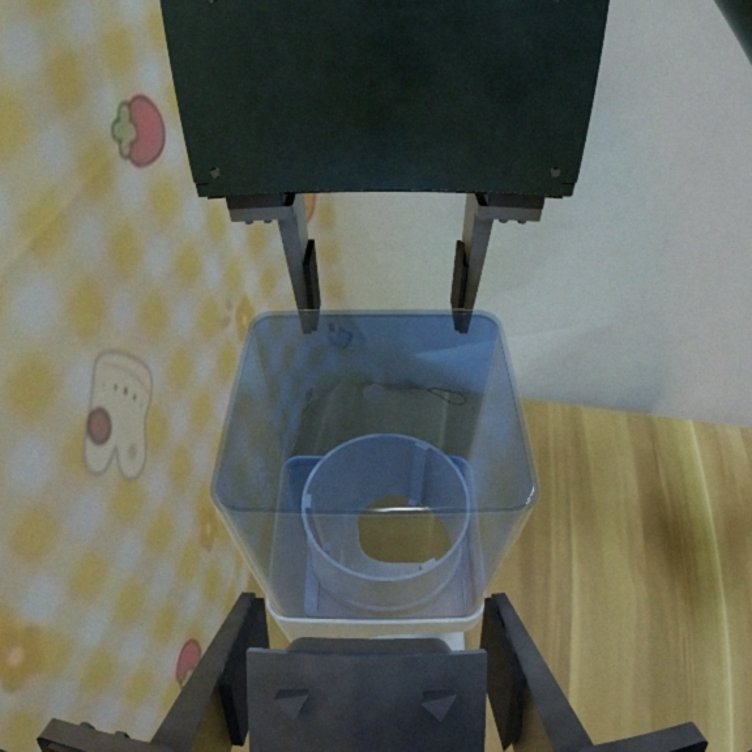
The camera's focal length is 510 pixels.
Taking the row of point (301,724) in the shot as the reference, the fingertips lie above it.
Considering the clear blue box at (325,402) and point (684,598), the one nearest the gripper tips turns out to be the clear blue box.
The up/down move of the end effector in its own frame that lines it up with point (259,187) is 14.2 cm up.
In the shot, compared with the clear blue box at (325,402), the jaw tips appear lower.
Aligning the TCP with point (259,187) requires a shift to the left.
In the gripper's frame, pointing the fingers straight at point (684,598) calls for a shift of 30.2 cm right and 17.2 cm down.
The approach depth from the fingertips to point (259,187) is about 6.2 cm.
